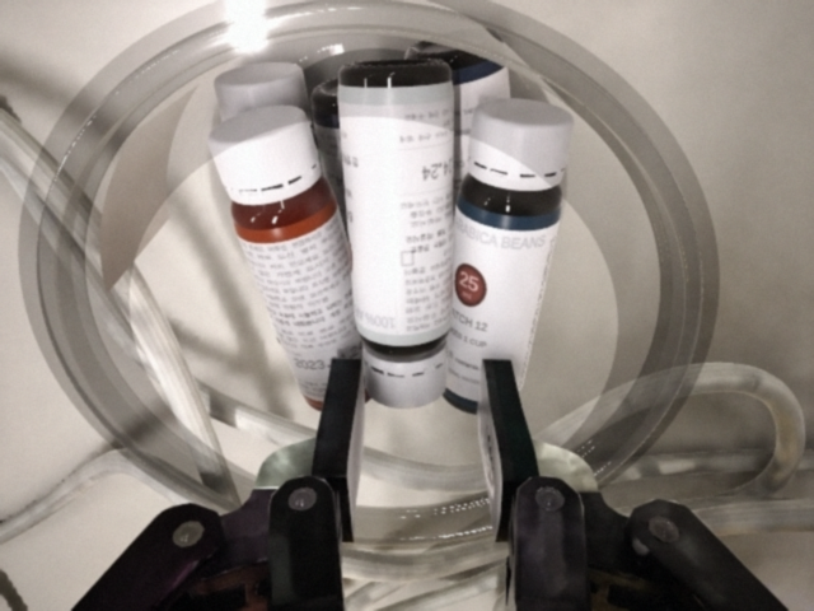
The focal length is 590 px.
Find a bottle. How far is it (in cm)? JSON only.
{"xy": [394, 172], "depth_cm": 11.8}
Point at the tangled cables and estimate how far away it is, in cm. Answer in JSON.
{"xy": [780, 465], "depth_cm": 21.7}
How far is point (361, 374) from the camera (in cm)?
14.1
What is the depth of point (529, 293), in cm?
13.7
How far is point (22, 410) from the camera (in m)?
0.224
